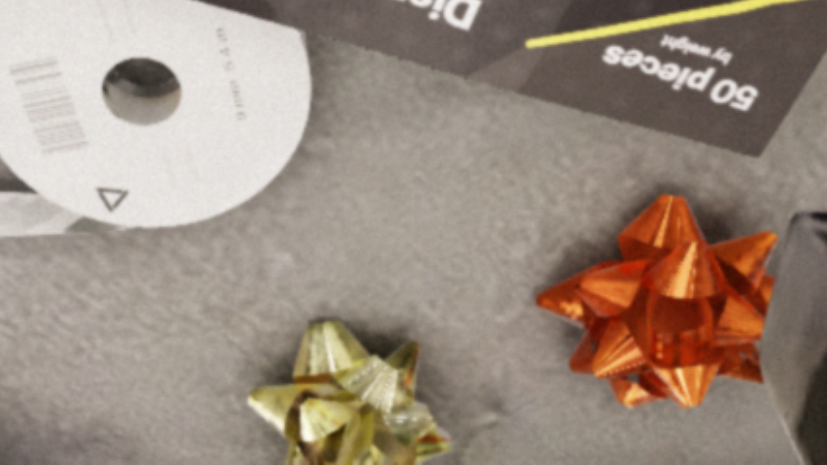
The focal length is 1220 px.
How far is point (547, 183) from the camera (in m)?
0.34
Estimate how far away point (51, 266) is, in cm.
35.1
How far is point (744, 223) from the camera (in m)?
0.34
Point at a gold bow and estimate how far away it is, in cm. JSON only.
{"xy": [332, 371], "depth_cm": 35.5}
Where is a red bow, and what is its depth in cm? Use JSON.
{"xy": [682, 283], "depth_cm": 32.3}
